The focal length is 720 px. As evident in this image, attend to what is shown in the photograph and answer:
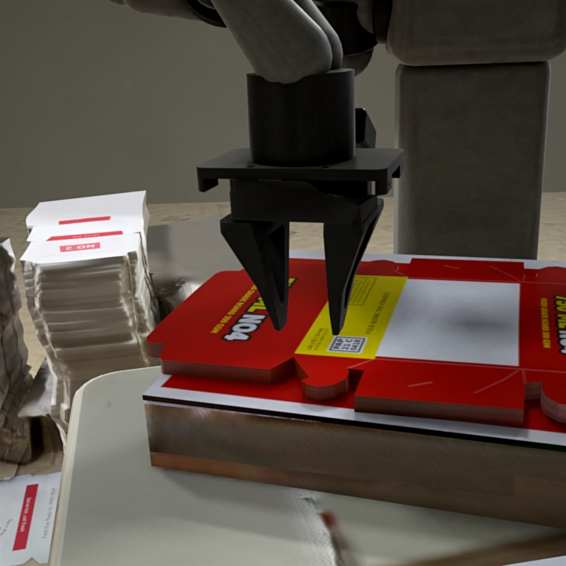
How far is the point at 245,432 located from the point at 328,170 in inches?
7.37

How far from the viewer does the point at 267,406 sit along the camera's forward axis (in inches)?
17.82

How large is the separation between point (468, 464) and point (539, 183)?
51.7 centimetres

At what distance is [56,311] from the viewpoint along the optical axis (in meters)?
1.32

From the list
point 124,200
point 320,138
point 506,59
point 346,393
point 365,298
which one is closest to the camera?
point 320,138

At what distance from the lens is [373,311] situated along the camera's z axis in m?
0.55

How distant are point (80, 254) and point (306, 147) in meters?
1.04

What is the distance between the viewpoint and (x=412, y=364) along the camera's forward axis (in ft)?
1.53

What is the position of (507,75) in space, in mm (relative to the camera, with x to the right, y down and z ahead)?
(250, -231, 801)

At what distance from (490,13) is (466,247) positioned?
264mm

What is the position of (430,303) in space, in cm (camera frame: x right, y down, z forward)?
(11.5, 1.6, 55.8)

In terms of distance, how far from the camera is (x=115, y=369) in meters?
1.38

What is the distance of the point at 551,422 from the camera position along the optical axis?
0.41m

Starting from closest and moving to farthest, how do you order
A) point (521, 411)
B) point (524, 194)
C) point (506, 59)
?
point (521, 411), point (506, 59), point (524, 194)

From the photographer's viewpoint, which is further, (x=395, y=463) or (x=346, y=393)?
(x=346, y=393)

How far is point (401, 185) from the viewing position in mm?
856

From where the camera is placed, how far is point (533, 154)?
32.53 inches

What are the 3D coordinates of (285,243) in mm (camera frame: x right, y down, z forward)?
(1, -23, 431)

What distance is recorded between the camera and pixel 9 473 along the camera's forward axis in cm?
180.5

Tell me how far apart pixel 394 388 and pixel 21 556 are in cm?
134.3

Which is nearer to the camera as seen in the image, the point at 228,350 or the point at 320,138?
the point at 320,138

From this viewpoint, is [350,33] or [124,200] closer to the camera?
[350,33]

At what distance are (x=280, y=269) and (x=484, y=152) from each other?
0.48 m
